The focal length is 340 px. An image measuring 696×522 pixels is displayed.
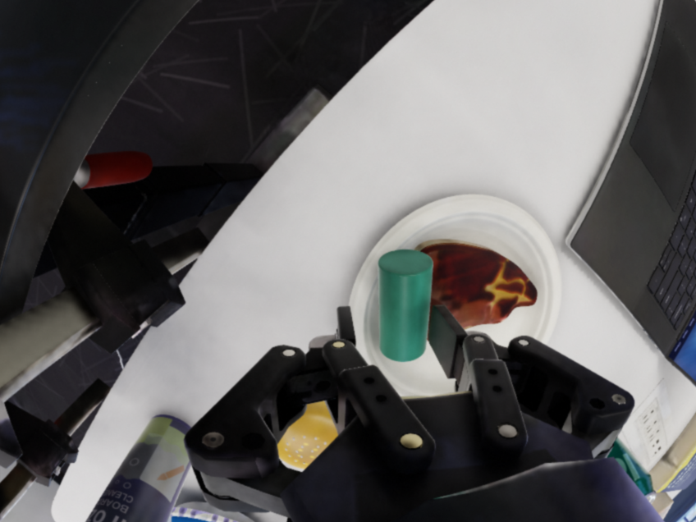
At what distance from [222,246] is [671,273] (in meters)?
0.378

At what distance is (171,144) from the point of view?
86.5 centimetres

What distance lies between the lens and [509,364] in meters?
0.118

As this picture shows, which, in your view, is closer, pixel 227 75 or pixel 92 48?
pixel 92 48

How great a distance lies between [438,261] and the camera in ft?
0.629

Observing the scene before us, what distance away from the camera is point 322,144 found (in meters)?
0.186

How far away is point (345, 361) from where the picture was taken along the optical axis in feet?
0.362

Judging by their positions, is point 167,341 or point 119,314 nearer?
point 119,314

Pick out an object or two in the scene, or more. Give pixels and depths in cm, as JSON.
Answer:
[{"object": "green cylinder", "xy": [409, 303], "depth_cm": 17.1}]

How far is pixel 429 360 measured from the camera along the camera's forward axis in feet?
0.737

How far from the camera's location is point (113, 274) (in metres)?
0.106

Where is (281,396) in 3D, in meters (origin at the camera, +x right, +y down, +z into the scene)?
(-0.024, 0.050, 0.115)

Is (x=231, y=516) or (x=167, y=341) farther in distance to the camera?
(x=231, y=516)

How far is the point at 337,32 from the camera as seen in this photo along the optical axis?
0.802 metres

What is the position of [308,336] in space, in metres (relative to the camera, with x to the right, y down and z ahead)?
(-0.026, 0.051, 0.219)

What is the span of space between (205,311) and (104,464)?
0.891 feet

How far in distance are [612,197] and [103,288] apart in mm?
298

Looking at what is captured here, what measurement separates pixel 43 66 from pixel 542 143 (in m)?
0.246
